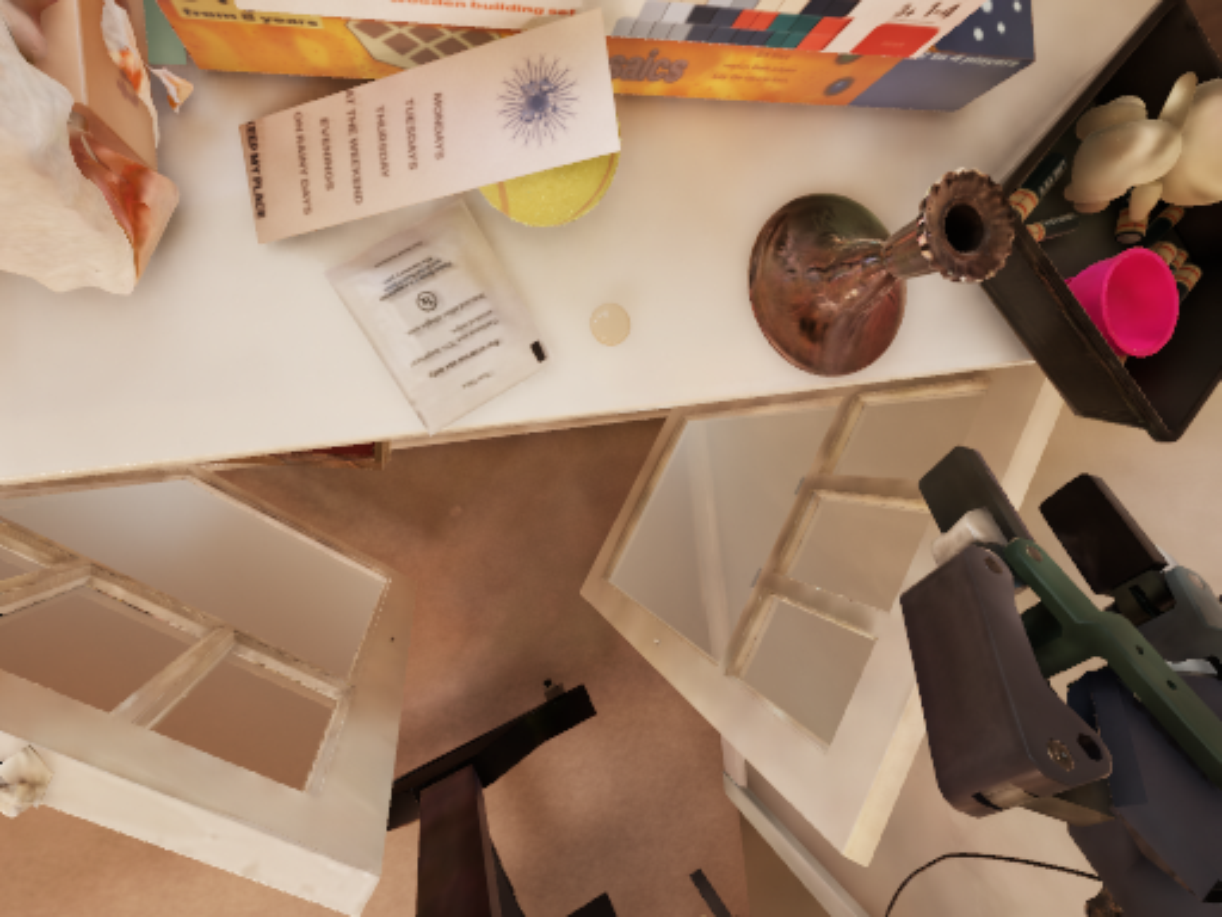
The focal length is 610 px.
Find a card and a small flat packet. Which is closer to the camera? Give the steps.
Card: pixel (449, 118), depth ≈ 22.0 cm
Small flat packet: pixel (442, 316), depth ≈ 26.2 cm
Depths: 22.0 < 26.2
Closer to the camera: card
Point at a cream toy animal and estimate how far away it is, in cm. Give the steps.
Pixel: (1118, 142)
Edge pixels: (1143, 100), (1143, 219)
Size in the image = 219 - 100 = 119 px
Actual size ≈ 6.1 cm
Depth = focal length × actual size / size in the image = 610 × 6.1 / 119 = 31.3 cm
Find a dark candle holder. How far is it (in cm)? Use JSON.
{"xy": [850, 297], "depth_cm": 29.2}
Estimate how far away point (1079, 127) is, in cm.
33.0
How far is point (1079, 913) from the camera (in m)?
0.649
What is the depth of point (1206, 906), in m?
0.117
